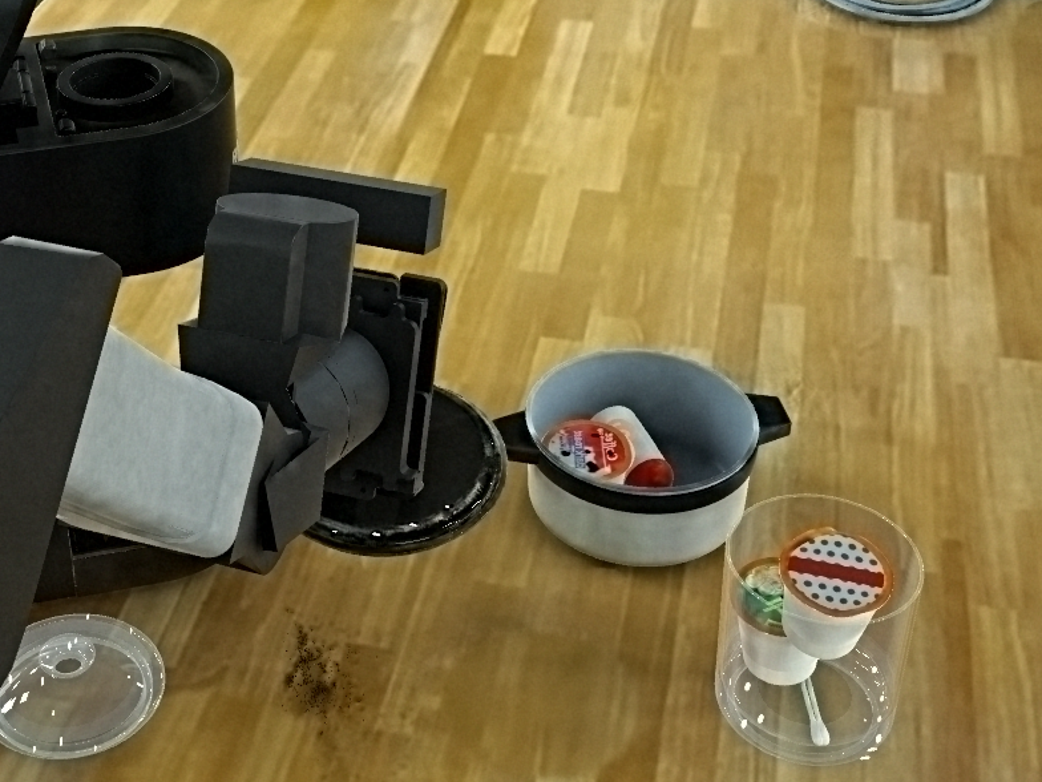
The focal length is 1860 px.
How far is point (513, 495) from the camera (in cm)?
105.1
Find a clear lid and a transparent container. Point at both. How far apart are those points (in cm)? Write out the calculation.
Clear lid: at (55, 700), depth ~ 90.5 cm
Transparent container: at (853, 696), depth ~ 84.6 cm
Gap across the image ~ 37.1 cm
Depth gap = 90.5 - 84.6 = 5.9 cm
Total distance = sqrt(gap across the image**2 + depth gap**2) = sqrt(37.1**2 + 5.9**2) = 37.6 cm
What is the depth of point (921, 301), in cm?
120.5
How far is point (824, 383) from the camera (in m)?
1.132
